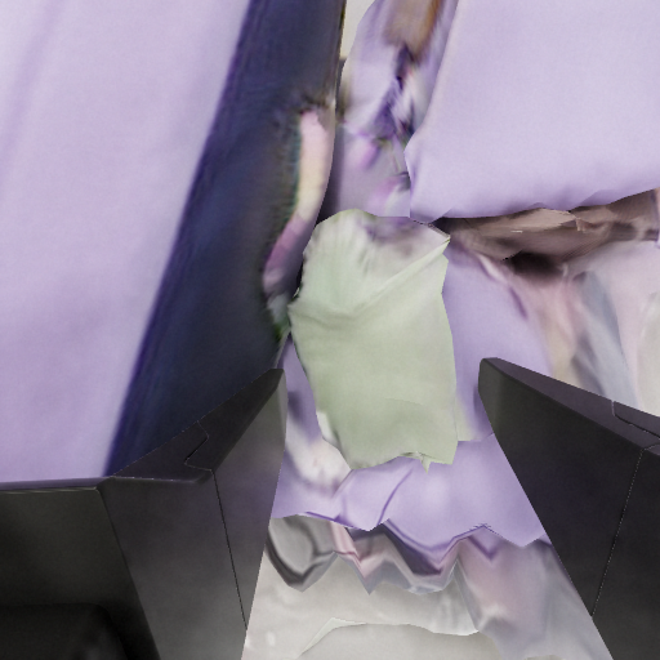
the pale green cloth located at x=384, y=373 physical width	0.05 m.
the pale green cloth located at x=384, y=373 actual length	0.07 m.
